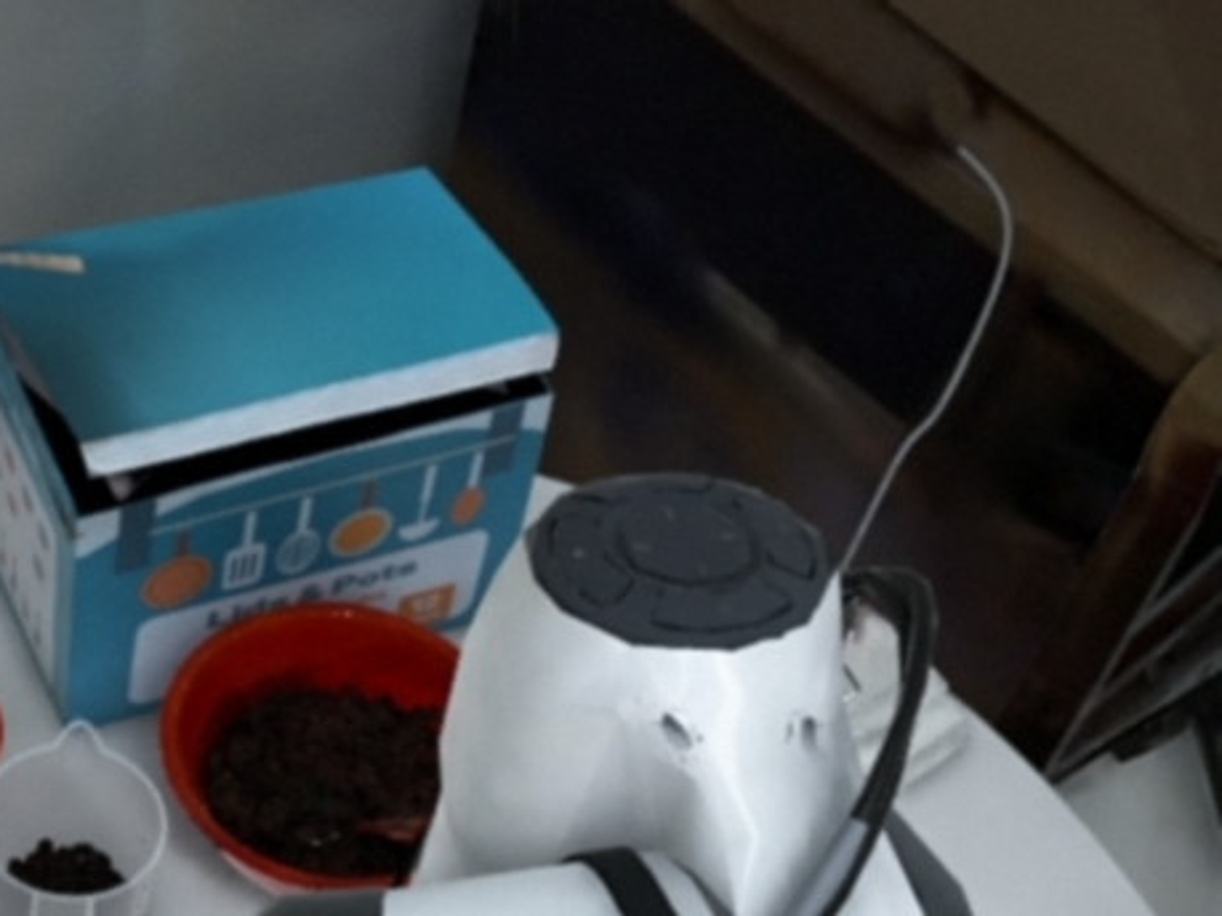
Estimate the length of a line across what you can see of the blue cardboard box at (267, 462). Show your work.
True size ~ 18.6 cm
Edge pixels: (220, 205), (294, 604)
Size in the image = sqrt((294 - 220)**2 + (604 - 205)**2) = 406 px
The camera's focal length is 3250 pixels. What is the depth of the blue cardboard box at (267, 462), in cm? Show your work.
Depth = focal length * true size / size in the image = 3250 * 18.6 / 406 = 148.9 cm
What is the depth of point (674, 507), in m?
0.743
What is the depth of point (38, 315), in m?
1.426
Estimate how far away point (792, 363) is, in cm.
199.5
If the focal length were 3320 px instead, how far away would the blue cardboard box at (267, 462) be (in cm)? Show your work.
Depth = focal length * true size / size in the image = 3320 * 18.6 / 406 = 152.1 cm
